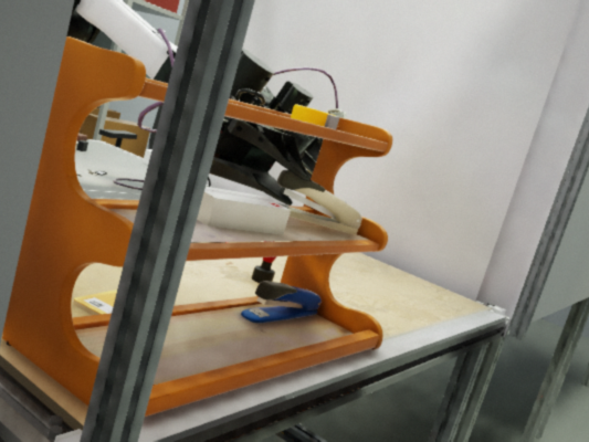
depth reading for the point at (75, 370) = 58 centimeters
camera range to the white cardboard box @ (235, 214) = 74 centimeters
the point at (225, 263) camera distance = 118 centimeters
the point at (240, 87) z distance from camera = 91 centimeters
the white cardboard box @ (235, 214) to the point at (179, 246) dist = 30 centimeters
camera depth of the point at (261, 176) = 89 centimeters
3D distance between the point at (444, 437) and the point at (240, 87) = 102 centimeters
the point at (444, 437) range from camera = 152 centimeters
